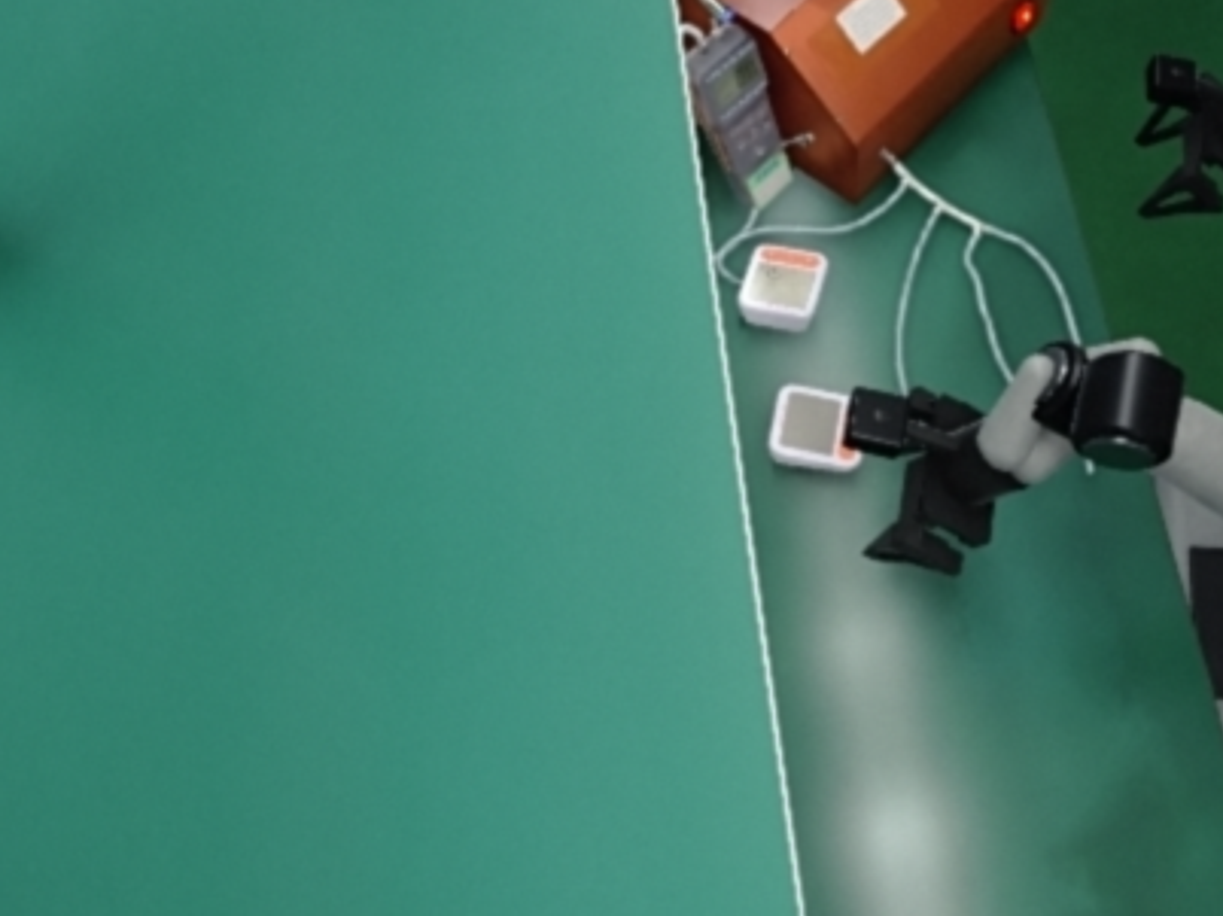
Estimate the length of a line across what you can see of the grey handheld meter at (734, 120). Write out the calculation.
Actual size ≈ 16.4 cm
Edge pixels: (711, 32), (758, 209)
Size in pixels = √((758 - 711)² + (209 - 32)²) = 183 px
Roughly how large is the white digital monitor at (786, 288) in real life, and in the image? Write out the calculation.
Actual size ≈ 7.0 cm
Edge pixels: (742, 280), (818, 295)
Size in pixels = √((818 - 742)² + (295 - 280)²) = 77 px
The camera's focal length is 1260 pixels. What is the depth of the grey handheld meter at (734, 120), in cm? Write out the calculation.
Depth = focal length · actual size / size in pixels = 1260 · 16.4 / 183 = 112.9 cm
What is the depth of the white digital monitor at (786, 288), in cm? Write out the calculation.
Depth = focal length · actual size / size in pixels = 1260 · 7.0 / 77 = 114.5 cm
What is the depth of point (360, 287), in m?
0.503
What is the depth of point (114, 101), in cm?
55.0
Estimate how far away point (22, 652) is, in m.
0.450
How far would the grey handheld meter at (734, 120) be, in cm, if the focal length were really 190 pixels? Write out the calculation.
Depth = focal length · actual size / size in pixels = 190 · 16.4 / 183 = 17.0 cm
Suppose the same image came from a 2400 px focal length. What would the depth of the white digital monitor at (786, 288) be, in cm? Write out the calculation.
Depth = focal length · actual size / size in pixels = 2400 · 7.0 / 77 = 218.2 cm
